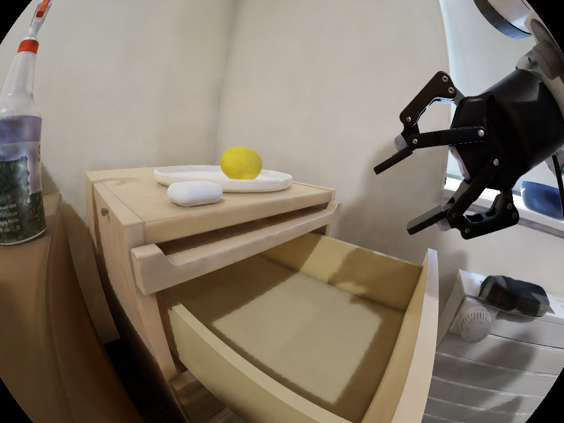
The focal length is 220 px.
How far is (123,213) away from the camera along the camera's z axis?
0.552ft

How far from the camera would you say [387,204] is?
1.607 ft

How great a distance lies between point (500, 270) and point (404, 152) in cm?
47.0

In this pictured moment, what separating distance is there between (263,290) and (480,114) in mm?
411

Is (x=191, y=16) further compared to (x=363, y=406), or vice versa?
(x=191, y=16)

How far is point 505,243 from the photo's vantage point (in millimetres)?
316

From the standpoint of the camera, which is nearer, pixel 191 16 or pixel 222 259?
pixel 222 259

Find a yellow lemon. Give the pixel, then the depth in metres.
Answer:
[241, 164], 0.335 metres

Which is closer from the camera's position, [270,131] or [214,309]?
[214,309]

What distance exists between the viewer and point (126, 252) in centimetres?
15.0

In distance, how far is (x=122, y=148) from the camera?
1.798ft

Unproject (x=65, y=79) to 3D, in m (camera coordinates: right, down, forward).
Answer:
(-0.597, -0.365, 0.329)

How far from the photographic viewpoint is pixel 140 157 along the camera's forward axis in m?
0.61

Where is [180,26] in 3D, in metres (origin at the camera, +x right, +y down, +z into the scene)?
(-0.359, -0.663, 0.547)

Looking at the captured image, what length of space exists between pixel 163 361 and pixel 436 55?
74.7 centimetres

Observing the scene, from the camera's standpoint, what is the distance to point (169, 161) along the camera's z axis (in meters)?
0.70

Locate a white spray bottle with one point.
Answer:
(28, 172)

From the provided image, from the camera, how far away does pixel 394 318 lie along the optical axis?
1.094 ft

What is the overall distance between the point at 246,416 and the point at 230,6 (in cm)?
121.2
